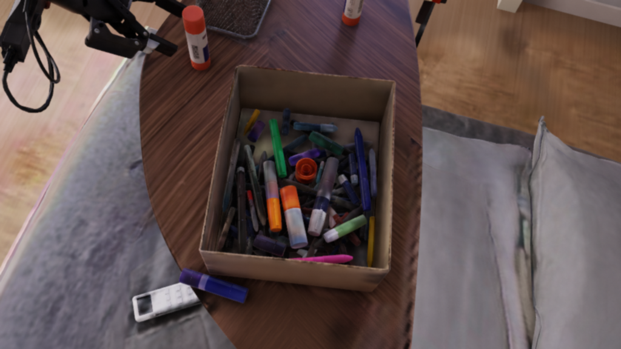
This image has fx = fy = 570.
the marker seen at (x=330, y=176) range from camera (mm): 685
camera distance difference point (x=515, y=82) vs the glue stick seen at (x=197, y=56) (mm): 1332
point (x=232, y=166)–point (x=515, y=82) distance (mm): 1680
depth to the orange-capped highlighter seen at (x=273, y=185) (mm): 676
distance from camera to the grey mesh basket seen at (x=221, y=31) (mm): 821
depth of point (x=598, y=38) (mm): 2213
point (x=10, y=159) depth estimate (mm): 1829
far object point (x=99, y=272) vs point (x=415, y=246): point (x=99, y=272)
